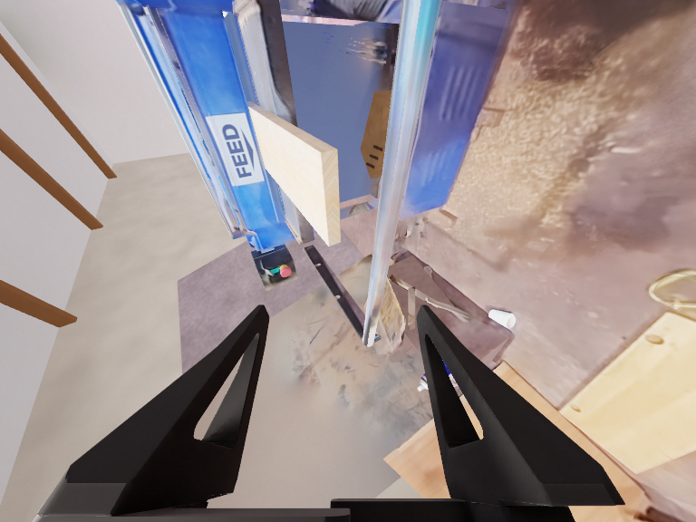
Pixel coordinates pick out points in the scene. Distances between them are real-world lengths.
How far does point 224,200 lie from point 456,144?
0.96 meters

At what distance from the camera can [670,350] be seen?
615mm

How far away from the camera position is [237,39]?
1.653 feet

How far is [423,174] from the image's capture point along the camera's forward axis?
0.92 m

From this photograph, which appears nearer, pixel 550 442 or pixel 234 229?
pixel 550 442

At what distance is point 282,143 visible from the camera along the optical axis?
39.2 cm

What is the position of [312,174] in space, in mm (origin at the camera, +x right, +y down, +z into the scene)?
(-54, -131, 314)

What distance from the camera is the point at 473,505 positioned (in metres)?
0.07

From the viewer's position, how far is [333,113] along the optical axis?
814 millimetres

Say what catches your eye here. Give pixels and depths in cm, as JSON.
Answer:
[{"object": "light wooden board", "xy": [311, 174], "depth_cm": 31.7}, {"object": "scrap", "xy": [393, 325], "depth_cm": 121.9}]

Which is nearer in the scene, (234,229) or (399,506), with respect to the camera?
(399,506)

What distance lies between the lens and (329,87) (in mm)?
756

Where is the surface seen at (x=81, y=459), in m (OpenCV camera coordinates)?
(-0.068, 0.050, 0.053)

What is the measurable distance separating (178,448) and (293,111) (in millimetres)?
569

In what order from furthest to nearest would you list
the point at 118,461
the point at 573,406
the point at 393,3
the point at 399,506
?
the point at 573,406
the point at 393,3
the point at 399,506
the point at 118,461

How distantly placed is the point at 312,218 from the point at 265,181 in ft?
1.23

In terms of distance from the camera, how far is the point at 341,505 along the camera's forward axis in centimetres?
7.7

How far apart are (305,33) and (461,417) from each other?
96.4 cm
